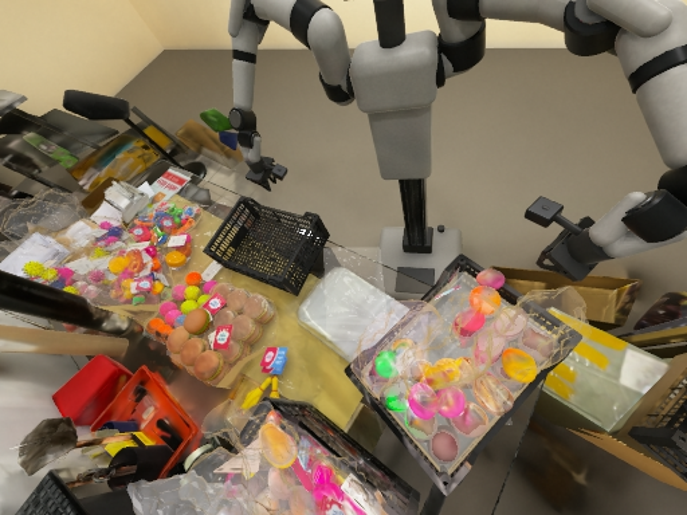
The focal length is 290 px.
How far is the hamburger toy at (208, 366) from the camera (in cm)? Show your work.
True span ≈ 8.7 cm
Opposite edges: (208, 350), (208, 380)
Span in pixels = 380 − 350 = 30 px
Distance from the camera = focal length × true span / span in pixels = 290 × 8.7 / 30 = 84.1 cm
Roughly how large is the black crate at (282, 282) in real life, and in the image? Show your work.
True span ≈ 41.1 cm
Opposite edges: (222, 221), (316, 258)
Span in pixels = √((316 − 222)² + (258 − 221)²) = 101 px
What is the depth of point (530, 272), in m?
1.416
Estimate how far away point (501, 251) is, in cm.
173.7
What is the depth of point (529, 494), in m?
1.220
